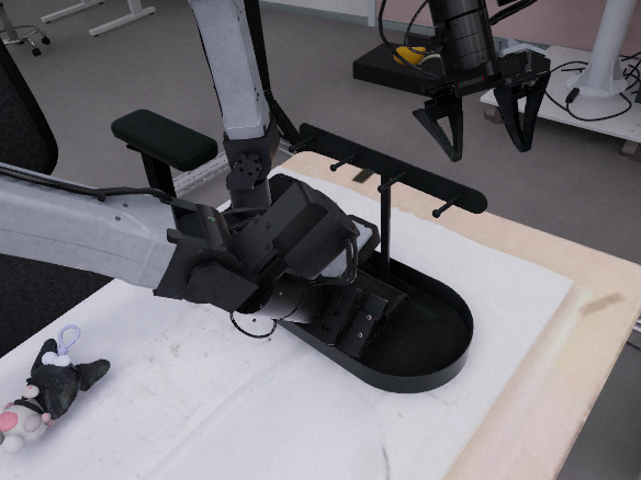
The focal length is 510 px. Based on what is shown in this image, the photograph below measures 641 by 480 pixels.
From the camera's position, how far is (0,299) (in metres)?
0.987

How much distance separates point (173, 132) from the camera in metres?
0.919

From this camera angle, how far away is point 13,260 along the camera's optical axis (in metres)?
1.079

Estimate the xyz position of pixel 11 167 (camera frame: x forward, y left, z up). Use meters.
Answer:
(0.345, 0.213, 0.050)

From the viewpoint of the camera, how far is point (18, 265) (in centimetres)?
106.4

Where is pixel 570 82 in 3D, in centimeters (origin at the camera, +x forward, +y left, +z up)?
(221.2, -101.7, 64.2)

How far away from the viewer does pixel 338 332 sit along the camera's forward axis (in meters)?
0.519

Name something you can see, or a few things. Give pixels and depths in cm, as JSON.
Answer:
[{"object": "black oval tray", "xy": [388, 364], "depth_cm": 57.5}, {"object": "plush toy", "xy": [31, 410], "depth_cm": 51.4}]

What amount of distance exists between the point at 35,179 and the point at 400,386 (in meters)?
0.393

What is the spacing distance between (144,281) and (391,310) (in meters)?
0.321

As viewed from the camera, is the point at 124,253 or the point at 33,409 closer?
the point at 124,253

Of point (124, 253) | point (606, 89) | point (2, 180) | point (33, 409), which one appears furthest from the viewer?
point (606, 89)

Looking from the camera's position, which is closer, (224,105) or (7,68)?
(224,105)

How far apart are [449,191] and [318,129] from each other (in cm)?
17.4

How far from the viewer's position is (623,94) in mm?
2119

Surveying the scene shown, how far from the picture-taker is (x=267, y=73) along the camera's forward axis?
206.5 cm

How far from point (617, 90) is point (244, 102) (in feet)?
6.453

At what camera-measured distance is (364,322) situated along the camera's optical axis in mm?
529
